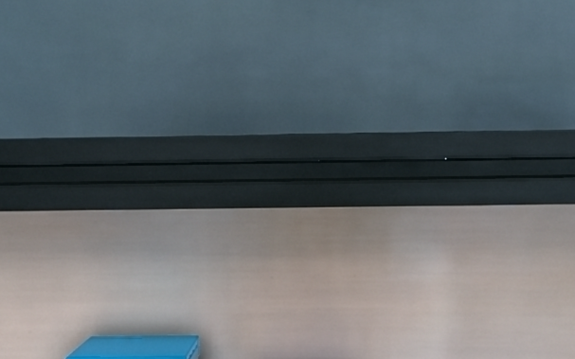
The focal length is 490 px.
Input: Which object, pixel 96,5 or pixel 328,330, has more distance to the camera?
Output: pixel 96,5
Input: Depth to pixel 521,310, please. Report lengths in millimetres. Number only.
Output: 147
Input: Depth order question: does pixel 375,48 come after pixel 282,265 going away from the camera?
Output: Yes.
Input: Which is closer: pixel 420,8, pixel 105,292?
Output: pixel 105,292
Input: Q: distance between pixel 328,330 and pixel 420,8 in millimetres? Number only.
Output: 938
